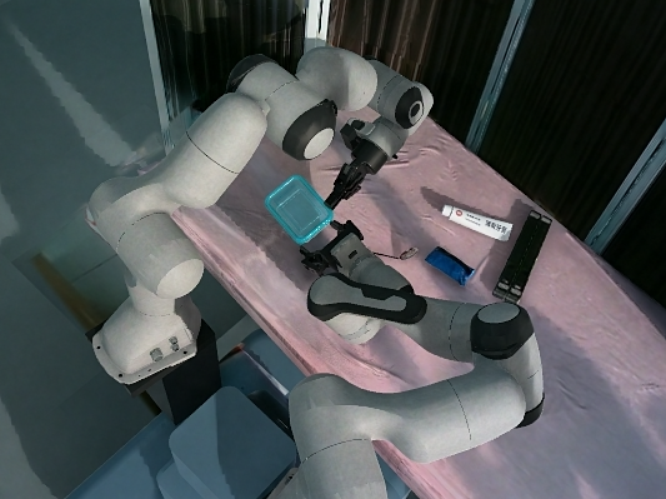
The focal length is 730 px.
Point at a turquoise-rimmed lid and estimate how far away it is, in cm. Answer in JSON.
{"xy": [294, 210], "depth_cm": 165.7}
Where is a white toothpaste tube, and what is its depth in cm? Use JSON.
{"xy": [486, 228], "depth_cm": 178.9}
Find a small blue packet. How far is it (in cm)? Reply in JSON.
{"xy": [461, 272], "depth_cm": 169.1}
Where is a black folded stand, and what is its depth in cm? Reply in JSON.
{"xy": [502, 290], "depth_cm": 168.8}
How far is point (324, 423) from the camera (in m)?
1.073
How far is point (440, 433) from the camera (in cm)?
107.1
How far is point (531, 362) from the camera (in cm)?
117.4
